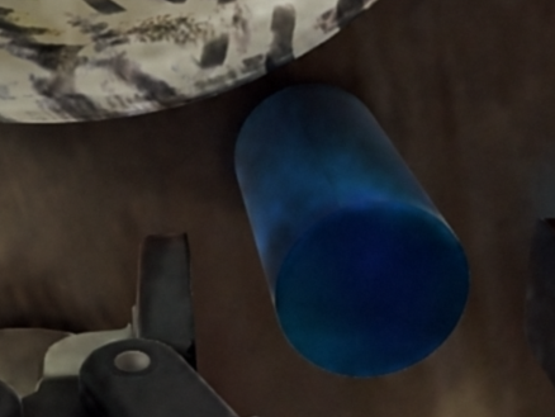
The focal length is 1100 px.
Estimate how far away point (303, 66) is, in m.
0.21
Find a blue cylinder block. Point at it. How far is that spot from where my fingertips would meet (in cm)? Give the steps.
Where the fingertips would meet: at (354, 267), depth ~ 17.3 cm
Blue cylinder block: at (394, 273), depth ~ 16.0 cm
Ahead = object depth - fingertip depth = 16.0 - 17.3 = -1.3 cm
Right of the fingertips ~ 0.4 cm
Down from the fingertips ~ 0.0 cm
Straight-line distance = sqrt(ahead**2 + right**2 + down**2) = sqrt((-1.3)**2 + 0.4**2 + 0.0**2) = 1.4 cm
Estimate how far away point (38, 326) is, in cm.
22.8
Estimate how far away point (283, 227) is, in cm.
16.5
